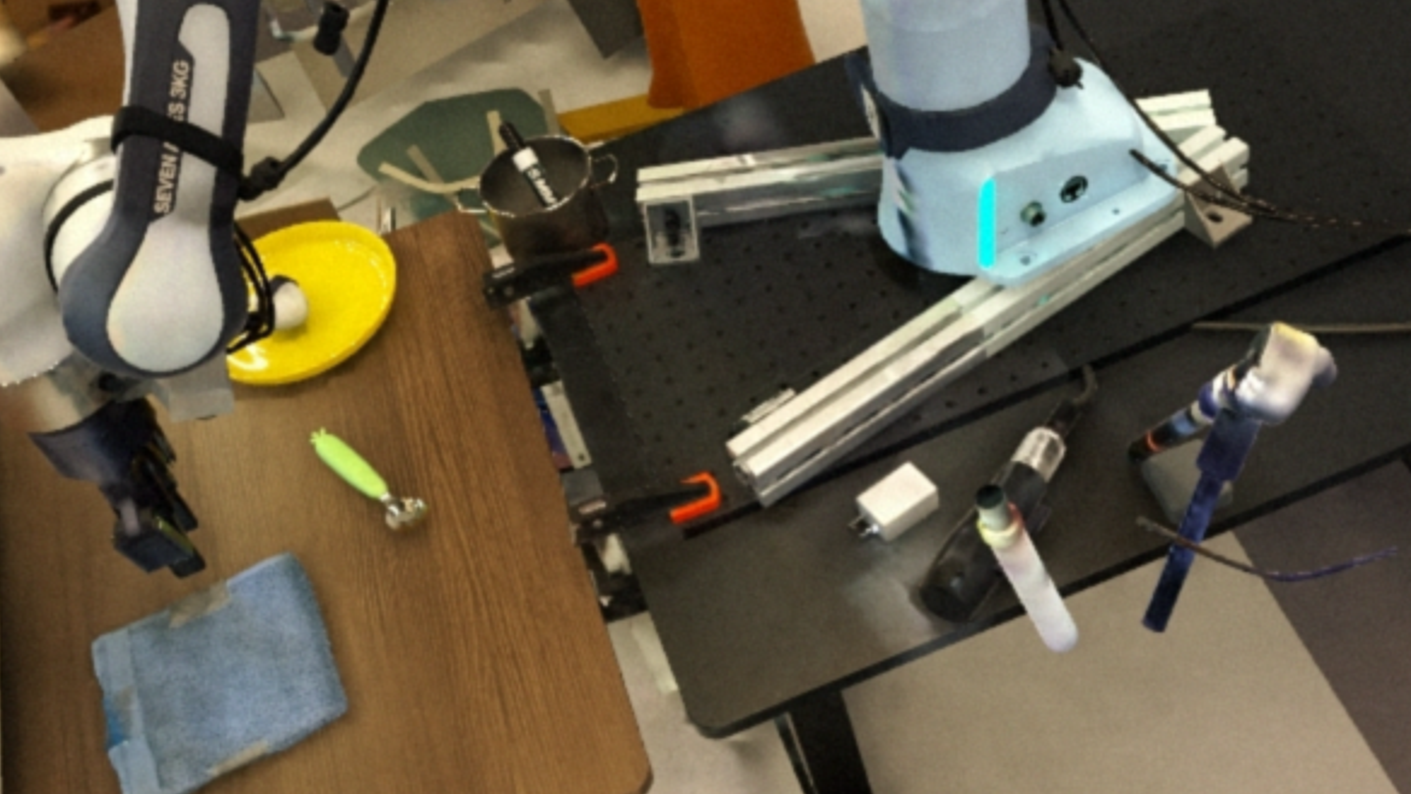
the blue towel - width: 17 cm
